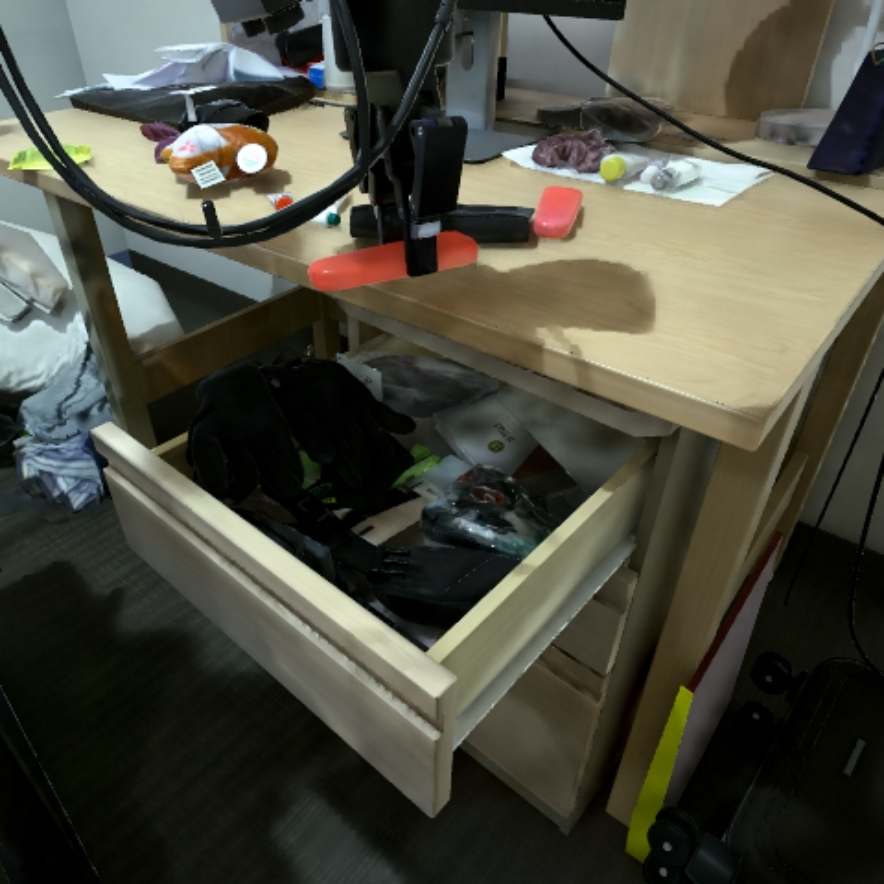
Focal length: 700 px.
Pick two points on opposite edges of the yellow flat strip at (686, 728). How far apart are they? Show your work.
Actual size ≈ 46.0 cm
Edges: (626, 851), (782, 538)
Apparent size = √((782 − 626)² + (851 − 538)²) = 350 px
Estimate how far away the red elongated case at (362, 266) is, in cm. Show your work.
Actual size ≈ 6.6 cm
Edges: (309, 277), (404, 258)
Apparent size = √((404 − 309)² + (277 − 258)²) = 97 px
Distance = focal length × actual size ÷ apparent size = 700 × 6.6 ÷ 97 = 47.6 cm
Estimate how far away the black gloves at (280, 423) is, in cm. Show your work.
Actual size ≈ 19.2 cm
Edges: (188, 436), (390, 408)
Apparent size = √((390 − 188)² + (436 − 408)²) = 204 px
Distance = focal length × actual size ÷ apparent size = 700 × 19.2 ÷ 204 = 65.9 cm
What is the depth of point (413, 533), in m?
0.64
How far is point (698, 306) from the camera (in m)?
0.54
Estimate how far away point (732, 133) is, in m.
0.96
